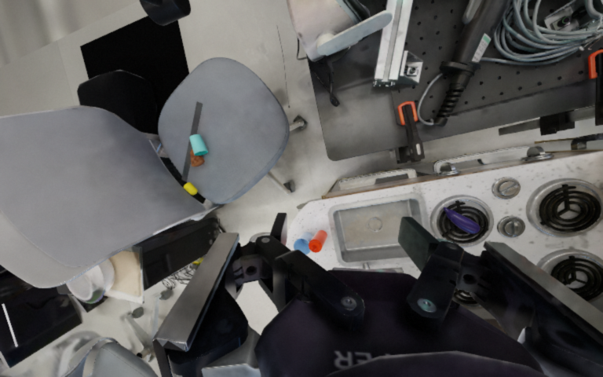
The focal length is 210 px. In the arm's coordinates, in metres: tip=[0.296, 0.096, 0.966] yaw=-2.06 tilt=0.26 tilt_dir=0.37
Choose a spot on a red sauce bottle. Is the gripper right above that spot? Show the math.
Red sauce bottle: pixel (316, 246)
Where the gripper would land: (349, 166)
Offset right in the picture ≈ -0.064 m
Offset up in the picture ≈ -0.175 m
Picture right, in the arm's axes = (cos(yaw), sin(yaw)) = (cos(-2.06), sin(-2.06)) = (-0.470, -0.883)
Picture up, in the arm's axes = (-sin(yaw), cos(yaw)) = (0.883, -0.470)
Move = offset right * picture right + offset up * picture up = -0.064 * (-0.470, -0.883) + (-0.175) * (0.883, -0.470) = (-0.124, 0.139) m
Target = tip + move = (0.296, 0.096) + (-0.124, 0.139) = (0.172, 0.235) m
Length of the move = sqrt((-0.124)^2 + 0.139^2) = 0.186 m
Lined up (within 0.02 m)? 0.186 >= 0.02, so no
